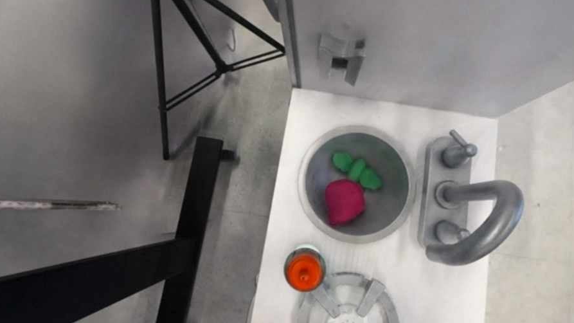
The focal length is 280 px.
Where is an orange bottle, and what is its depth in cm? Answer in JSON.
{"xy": [297, 276], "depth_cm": 27.9}
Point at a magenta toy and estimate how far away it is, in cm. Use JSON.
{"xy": [351, 204], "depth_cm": 39.4}
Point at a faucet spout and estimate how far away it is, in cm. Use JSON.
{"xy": [504, 190], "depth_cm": 23.8}
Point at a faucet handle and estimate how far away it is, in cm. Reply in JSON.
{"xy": [459, 152], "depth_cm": 34.3}
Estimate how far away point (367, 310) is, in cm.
34.0
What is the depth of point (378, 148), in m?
0.42
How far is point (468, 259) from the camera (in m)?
0.23
